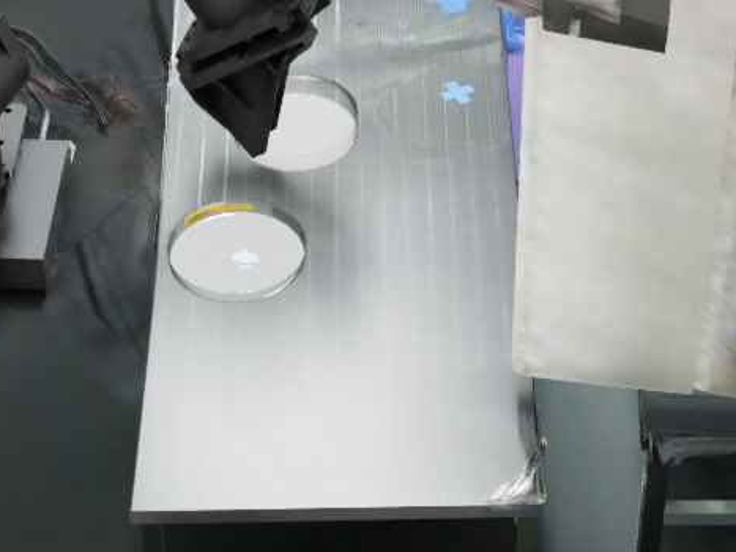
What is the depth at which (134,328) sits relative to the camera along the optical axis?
187.3 centimetres

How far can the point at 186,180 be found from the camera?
1.760m

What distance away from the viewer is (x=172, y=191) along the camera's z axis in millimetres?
1751

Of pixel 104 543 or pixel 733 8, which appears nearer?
pixel 733 8

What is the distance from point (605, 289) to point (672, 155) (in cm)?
11.6

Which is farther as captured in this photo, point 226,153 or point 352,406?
point 226,153

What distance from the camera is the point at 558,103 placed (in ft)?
4.629

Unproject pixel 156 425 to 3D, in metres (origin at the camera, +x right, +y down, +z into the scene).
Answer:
(-0.134, 0.095, 1.585)

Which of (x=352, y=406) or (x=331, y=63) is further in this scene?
(x=331, y=63)

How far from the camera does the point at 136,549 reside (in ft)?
5.622

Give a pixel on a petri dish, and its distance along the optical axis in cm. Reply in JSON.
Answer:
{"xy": [251, 264], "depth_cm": 169.2}

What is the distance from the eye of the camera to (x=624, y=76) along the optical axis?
1391 mm

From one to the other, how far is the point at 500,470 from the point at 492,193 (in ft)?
0.864

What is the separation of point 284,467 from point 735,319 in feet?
0.963

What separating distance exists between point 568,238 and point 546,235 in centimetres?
1.3

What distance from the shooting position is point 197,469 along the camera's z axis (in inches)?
61.30

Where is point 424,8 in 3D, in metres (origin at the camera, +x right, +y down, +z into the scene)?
(0.043, -0.204, 1.906)

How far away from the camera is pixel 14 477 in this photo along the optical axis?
176.4 cm
